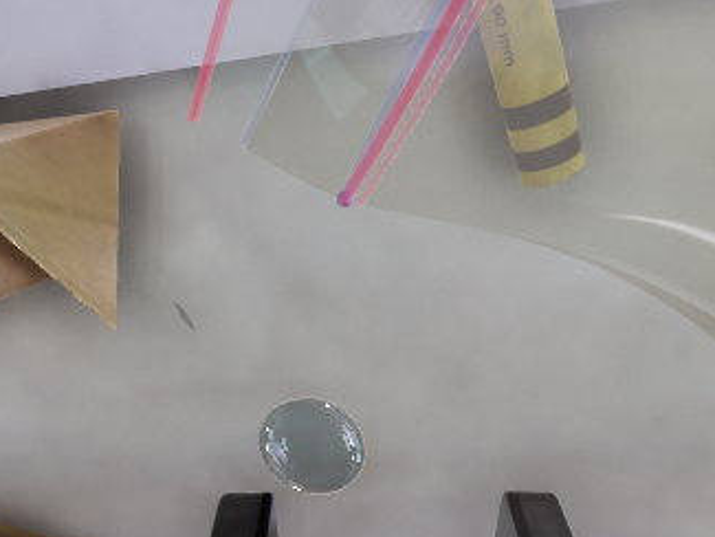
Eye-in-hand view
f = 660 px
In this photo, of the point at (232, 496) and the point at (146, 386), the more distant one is the point at (146, 386).
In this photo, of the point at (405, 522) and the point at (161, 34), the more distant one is the point at (405, 522).
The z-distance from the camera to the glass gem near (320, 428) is 0.101 meters.
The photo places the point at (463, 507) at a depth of 0.118 meters.
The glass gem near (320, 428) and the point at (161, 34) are 0.057 meters apart.
